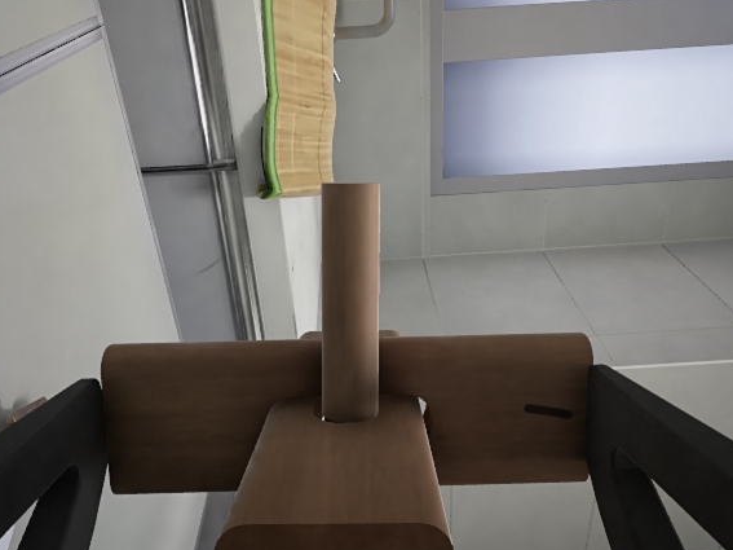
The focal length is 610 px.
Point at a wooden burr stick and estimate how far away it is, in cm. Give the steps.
Position in the image: (509, 382)
Opposite edges: (484, 335), (488, 483)
Span in pixels = √((488 − 484)² + (483 − 335)²) = 148 px
True span ≈ 2.8 cm
Depth = focal length × true span / span in pixels = 610 × 2.8 / 148 = 11.5 cm
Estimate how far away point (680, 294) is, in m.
1.31
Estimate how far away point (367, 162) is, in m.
1.41
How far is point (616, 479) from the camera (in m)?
0.10
